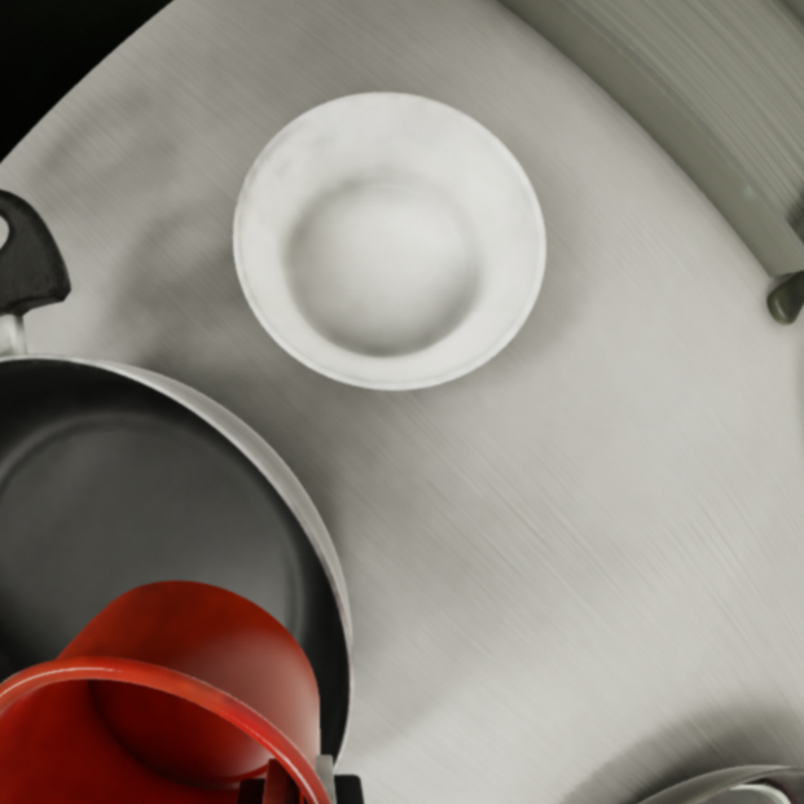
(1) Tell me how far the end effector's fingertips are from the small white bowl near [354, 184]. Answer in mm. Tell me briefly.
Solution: The small white bowl near [354, 184] is 267 millimeters away.
